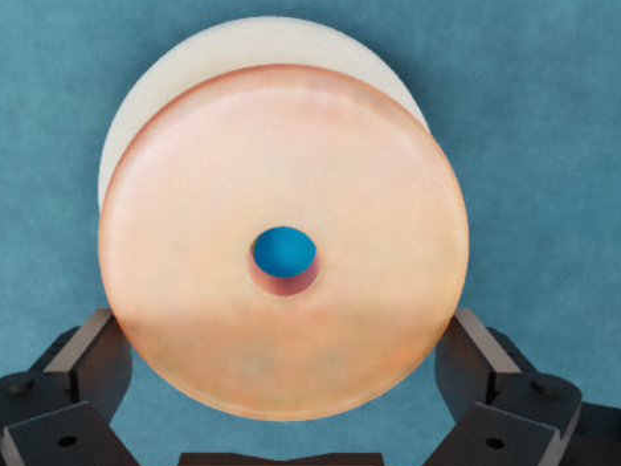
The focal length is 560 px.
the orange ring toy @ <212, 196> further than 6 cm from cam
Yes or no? Yes
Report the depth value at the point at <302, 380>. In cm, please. About 13.8 cm.
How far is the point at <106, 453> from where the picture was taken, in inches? 2.9 in or so.
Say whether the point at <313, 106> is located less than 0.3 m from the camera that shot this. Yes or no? Yes
